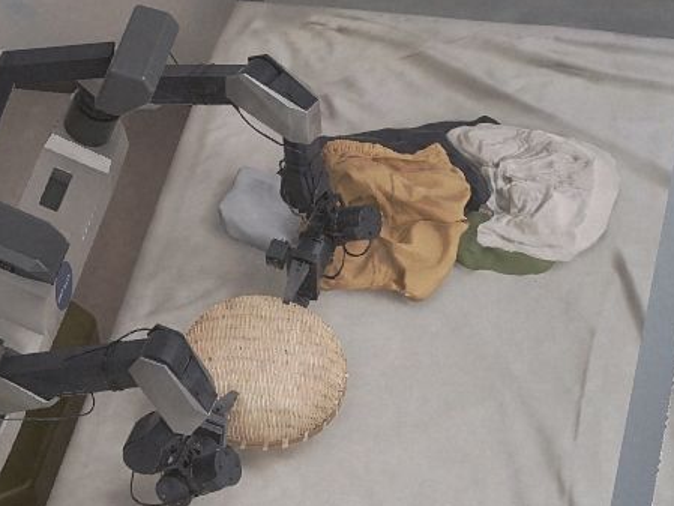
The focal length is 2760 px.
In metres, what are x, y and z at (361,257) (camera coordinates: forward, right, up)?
(4.469, 0.039, -0.007)

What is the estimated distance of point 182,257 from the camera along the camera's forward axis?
4.55 metres

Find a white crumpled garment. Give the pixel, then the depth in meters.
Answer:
[574,194], 4.546 meters

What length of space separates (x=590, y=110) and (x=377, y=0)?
1.952 ft

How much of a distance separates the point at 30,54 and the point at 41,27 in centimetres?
138.2

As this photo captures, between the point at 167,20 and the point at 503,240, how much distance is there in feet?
2.62

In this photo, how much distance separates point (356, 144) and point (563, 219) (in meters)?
0.36

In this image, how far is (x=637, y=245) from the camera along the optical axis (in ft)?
14.74

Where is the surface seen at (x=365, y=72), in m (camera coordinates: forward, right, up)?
(4.847, 0.050, 0.315)

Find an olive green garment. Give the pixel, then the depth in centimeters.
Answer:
(475, 253), 449.6 centimeters

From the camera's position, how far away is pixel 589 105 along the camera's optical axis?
4752mm

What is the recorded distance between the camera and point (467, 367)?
4.34 metres

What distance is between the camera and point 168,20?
399.2 cm

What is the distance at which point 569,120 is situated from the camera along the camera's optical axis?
473.7 cm

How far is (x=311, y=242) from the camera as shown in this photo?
14.297 feet

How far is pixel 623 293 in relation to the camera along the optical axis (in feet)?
14.53

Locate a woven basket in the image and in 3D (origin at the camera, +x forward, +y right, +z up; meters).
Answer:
[305,379], at (4.173, -0.048, -0.191)
